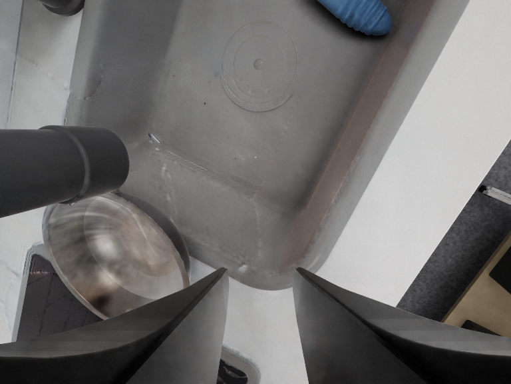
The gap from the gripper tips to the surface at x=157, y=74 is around 7.2 inches.
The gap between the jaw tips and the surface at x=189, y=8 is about 8.1 inches.
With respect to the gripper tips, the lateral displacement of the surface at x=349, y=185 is 1.8 inches right.
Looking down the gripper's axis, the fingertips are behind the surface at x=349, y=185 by 1.9 inches.
